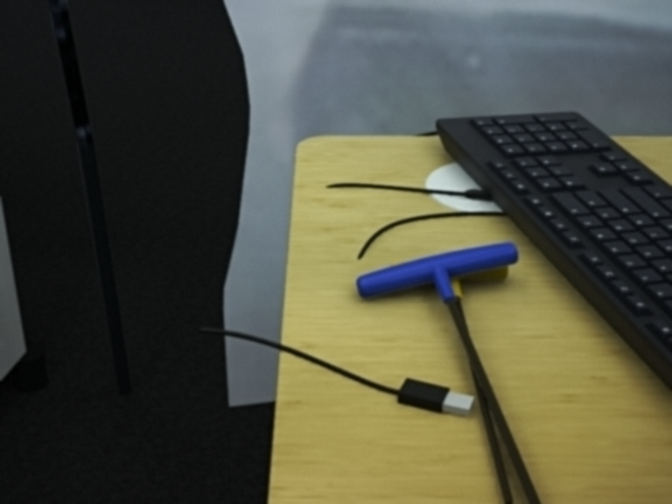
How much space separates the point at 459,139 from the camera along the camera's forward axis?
2.890 ft

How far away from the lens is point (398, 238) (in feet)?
2.589

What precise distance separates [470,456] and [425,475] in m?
0.029

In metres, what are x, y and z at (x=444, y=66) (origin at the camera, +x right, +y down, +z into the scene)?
(0.119, -0.205, 1.225)

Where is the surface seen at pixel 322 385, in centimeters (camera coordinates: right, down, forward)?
(-0.8, 7.7, 63.8)

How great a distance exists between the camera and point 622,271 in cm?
70.7

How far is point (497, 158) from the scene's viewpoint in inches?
33.56

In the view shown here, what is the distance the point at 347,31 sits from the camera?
1199 millimetres

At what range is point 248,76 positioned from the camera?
1.208m

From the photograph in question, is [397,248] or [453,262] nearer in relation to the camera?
[453,262]

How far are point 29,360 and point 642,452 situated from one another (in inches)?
53.00

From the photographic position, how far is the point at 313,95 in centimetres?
122.9

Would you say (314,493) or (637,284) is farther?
(637,284)

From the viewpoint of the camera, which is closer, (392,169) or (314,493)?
(314,493)

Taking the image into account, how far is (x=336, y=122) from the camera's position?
124.8cm

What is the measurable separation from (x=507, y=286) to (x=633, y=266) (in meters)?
0.082

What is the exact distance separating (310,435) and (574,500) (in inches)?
5.60
